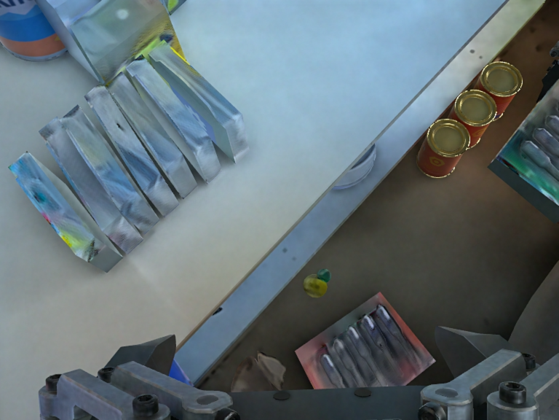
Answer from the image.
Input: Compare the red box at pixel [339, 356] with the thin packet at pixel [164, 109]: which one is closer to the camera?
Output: The thin packet
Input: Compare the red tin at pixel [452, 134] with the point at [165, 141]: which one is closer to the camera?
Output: The point at [165, 141]
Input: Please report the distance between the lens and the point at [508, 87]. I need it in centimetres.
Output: 75 centimetres
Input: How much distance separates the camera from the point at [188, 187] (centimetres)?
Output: 37 centimetres
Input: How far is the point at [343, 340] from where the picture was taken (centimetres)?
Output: 66 centimetres
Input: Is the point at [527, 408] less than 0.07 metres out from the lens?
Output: Nope
